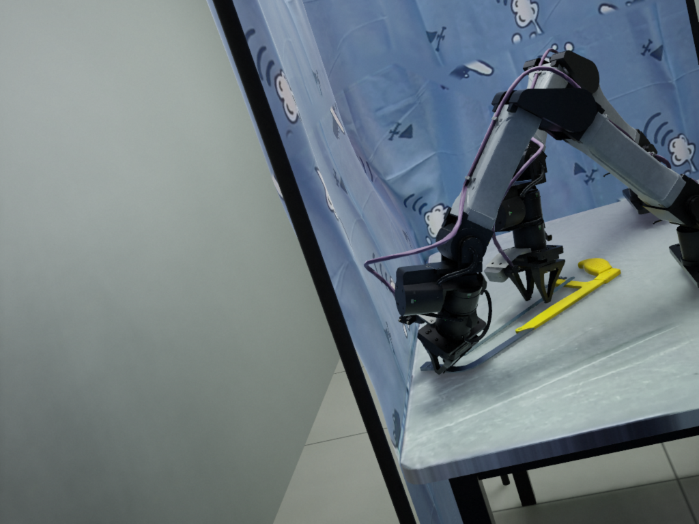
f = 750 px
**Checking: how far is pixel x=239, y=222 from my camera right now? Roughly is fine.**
About 2.8 meters

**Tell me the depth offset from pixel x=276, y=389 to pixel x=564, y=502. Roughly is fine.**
About -0.7 meters

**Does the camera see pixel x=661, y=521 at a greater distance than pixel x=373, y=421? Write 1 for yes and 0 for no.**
1

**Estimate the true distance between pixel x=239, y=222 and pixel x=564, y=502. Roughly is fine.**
About 1.5 meters

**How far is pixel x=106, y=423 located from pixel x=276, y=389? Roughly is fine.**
About 1.0 meters

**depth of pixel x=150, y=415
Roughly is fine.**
About 1.9 meters

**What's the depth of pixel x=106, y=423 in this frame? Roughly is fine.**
About 1.7 meters

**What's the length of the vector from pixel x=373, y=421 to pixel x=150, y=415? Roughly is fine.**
About 1.1 meters

